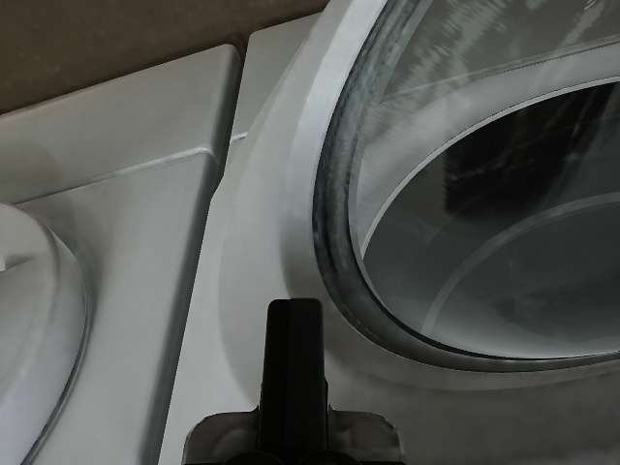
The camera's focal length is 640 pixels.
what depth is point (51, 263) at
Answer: approx. 20.3 in
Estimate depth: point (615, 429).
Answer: approx. 5.4 in
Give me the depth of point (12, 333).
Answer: approx. 18.3 in
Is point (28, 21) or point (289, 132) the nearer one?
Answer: point (289, 132)
